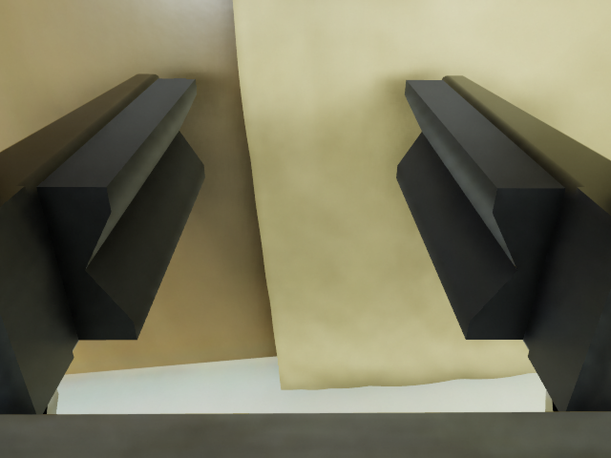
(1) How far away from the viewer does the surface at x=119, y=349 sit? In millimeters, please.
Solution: 178 millimeters, roughly.
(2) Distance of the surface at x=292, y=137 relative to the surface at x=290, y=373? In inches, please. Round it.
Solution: Roughly 3 inches in a straight line.
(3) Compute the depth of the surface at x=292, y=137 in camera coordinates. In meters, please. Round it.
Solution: About 0.14 meters from the camera.
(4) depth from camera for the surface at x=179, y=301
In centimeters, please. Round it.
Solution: Around 17 centimeters.
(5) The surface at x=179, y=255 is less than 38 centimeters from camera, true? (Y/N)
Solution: Y
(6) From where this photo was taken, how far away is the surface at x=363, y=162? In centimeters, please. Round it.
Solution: 14 centimeters or so.
